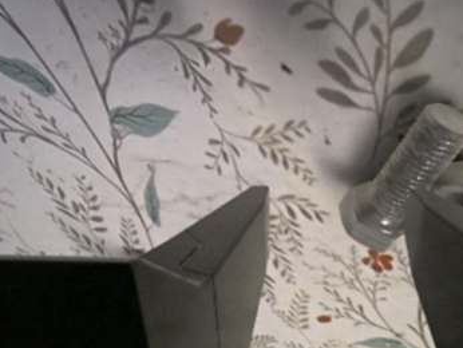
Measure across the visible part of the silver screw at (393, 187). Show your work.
True size ≈ 5.0 cm
Endpoints: (358, 241), (447, 105)
Apparent size = √((447 - 358)² + (241 - 105)²) = 163 px
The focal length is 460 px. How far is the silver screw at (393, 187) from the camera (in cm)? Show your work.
Distance from the camera = focal length × true size / apparent size = 460 × 5.0 / 163 = 14.1 cm
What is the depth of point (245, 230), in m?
0.080
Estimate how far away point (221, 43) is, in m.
0.146
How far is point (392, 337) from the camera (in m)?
0.237
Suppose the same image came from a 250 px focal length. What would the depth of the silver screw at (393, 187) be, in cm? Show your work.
Distance from the camera = focal length × true size / apparent size = 250 × 5.0 / 163 = 7.7 cm
